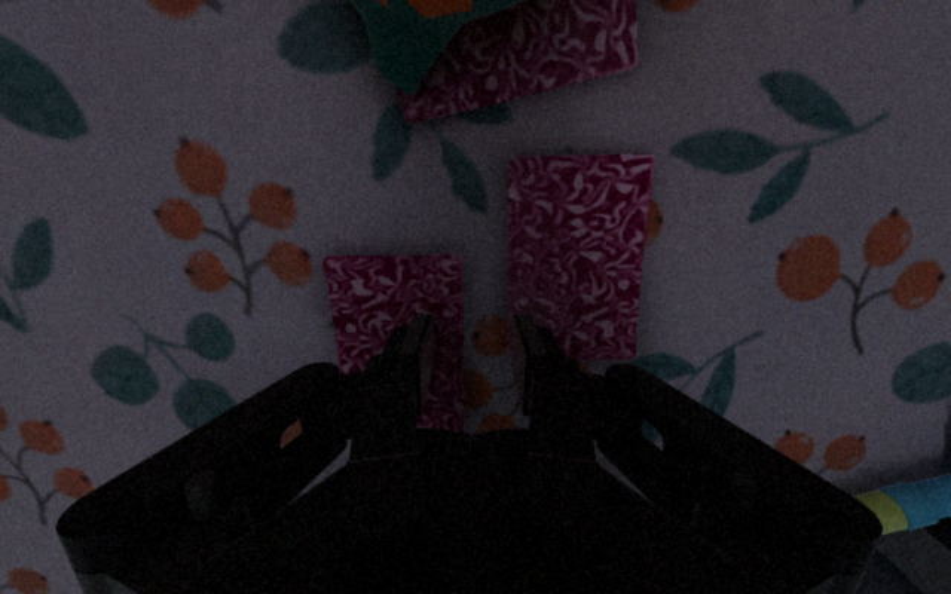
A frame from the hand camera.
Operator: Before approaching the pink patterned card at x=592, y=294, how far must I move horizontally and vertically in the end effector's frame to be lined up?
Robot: 5.2 cm right, 1.2 cm up
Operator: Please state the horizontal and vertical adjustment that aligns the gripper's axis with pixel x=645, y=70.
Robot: 6.4 cm right, 9.8 cm up
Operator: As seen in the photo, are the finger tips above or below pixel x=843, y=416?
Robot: above
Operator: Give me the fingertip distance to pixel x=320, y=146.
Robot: approximately 9.7 cm
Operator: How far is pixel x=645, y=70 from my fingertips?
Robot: approximately 12.0 cm
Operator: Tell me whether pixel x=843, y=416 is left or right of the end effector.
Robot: right
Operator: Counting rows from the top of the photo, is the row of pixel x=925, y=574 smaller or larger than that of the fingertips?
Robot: larger
